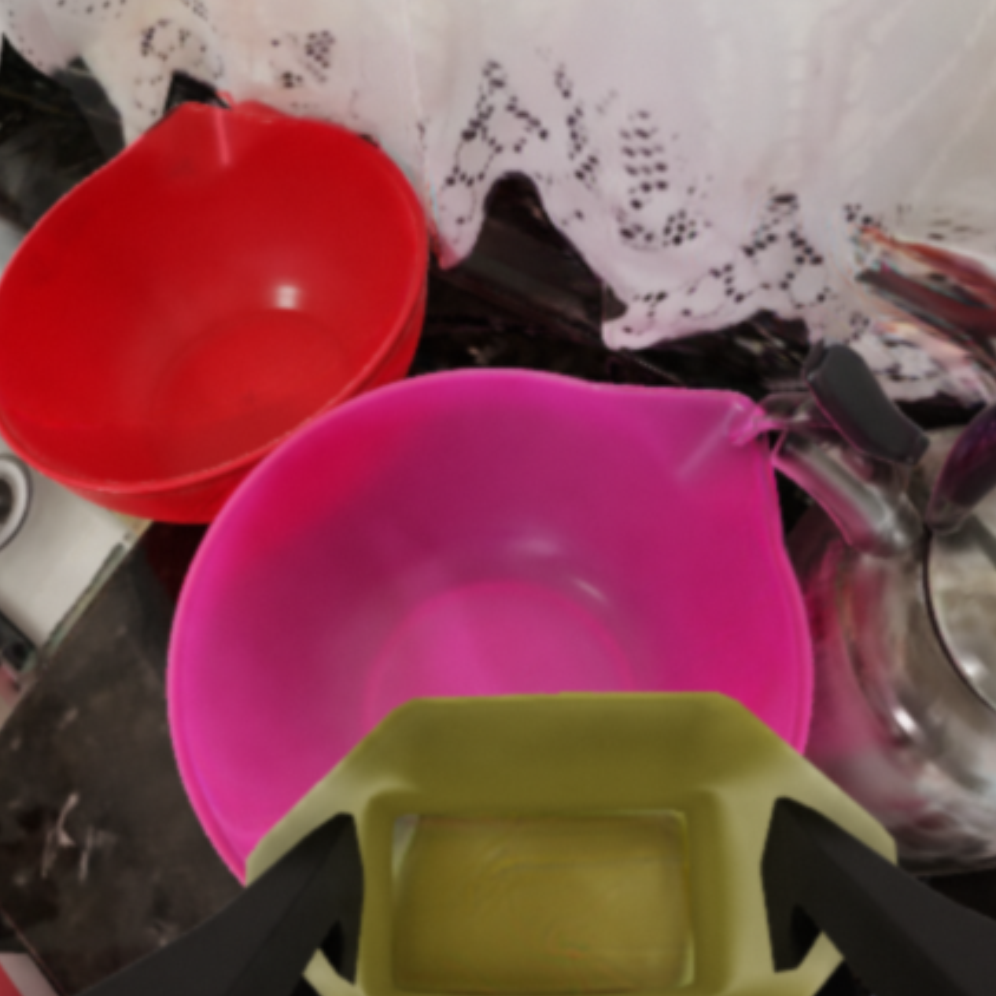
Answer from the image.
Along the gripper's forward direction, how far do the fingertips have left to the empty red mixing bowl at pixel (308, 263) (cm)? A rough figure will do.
35 cm
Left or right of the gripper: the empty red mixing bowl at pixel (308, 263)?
Left
